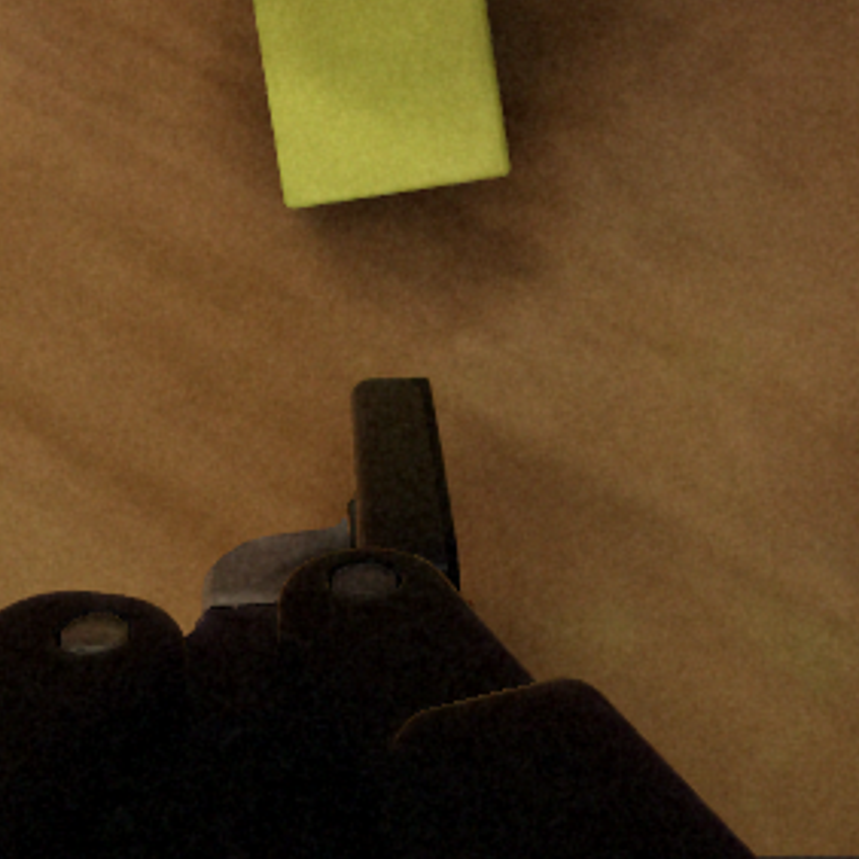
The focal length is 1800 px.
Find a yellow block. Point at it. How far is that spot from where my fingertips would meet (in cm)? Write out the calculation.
Where the fingertips would meet: at (671, 453), depth ≈ 17.1 cm
Yellow block: at (354, 25), depth ≈ 22.1 cm
Forward = object depth - fingertip depth = 22.1 - 17.1 = 5.0 cm
Right of the fingertips ≈ -2.8 cm
Down from the fingertips ≈ -4.8 cm
Straight-line distance = √(forward² + right² + down²) = √(5.0² + (-2.8)² + (-4.8)²) = 7.5 cm
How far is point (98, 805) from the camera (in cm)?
11.5
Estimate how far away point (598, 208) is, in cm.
24.6
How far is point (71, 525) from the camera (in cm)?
26.3
